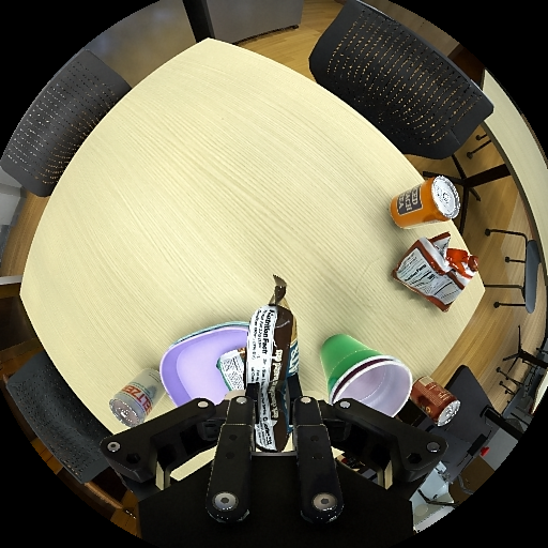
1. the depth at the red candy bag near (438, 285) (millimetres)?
238
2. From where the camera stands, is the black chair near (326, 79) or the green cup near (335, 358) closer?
green cup
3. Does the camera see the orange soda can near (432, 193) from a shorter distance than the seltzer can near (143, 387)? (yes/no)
yes
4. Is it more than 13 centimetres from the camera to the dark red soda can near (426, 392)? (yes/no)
yes
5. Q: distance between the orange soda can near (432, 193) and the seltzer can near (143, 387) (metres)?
0.459
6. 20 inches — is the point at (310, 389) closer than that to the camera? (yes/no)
yes
